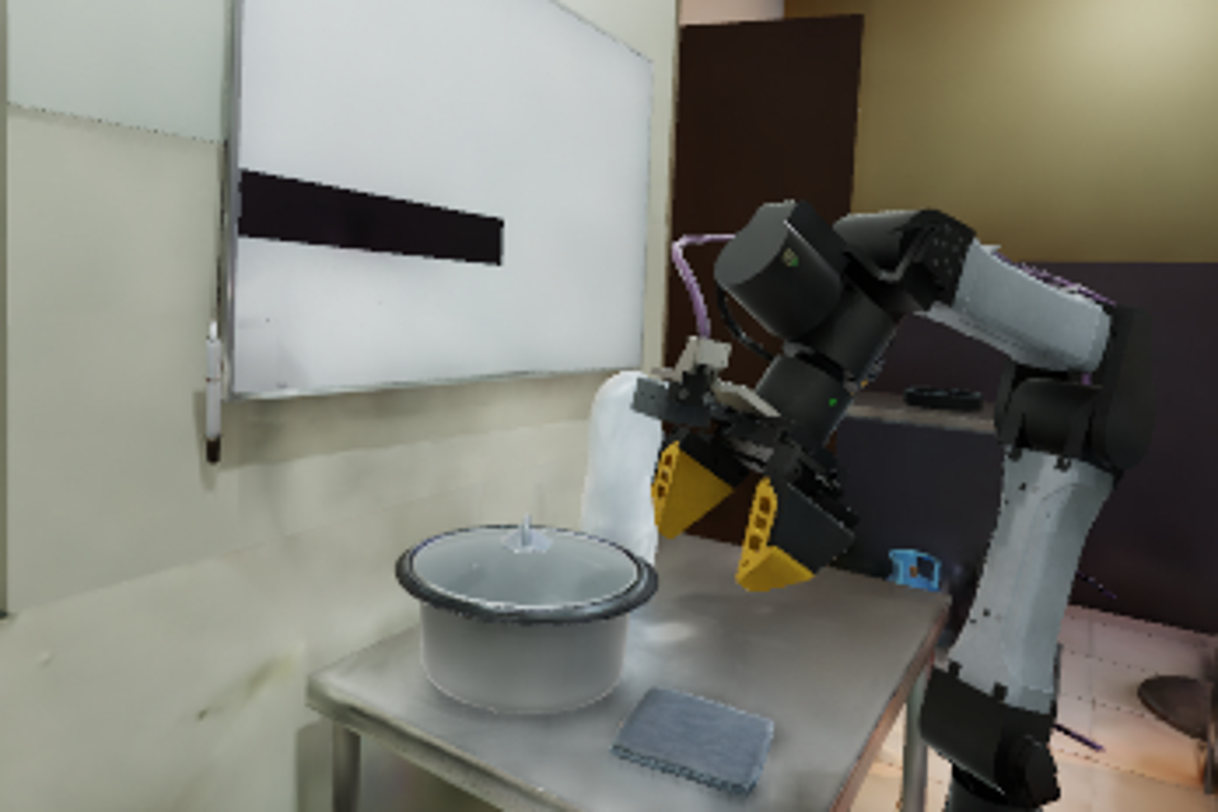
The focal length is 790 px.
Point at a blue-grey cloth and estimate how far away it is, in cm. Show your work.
Pixel: (659, 743)
Edges: (627, 717), (765, 761)
Apparent size = sqrt((765 - 627)**2 + (761 - 717)**2) = 145 px
Physical size ~ 14.1 cm
Distance = focal length * physical size / apparent size = 790 * 14.1 / 145 = 76.8 cm
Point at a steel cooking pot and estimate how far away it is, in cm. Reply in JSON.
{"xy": [561, 656], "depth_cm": 83.6}
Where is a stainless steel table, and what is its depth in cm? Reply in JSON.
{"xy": [859, 631], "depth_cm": 108.7}
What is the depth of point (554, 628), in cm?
82.9
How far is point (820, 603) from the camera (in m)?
1.182
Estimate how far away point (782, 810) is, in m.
0.702
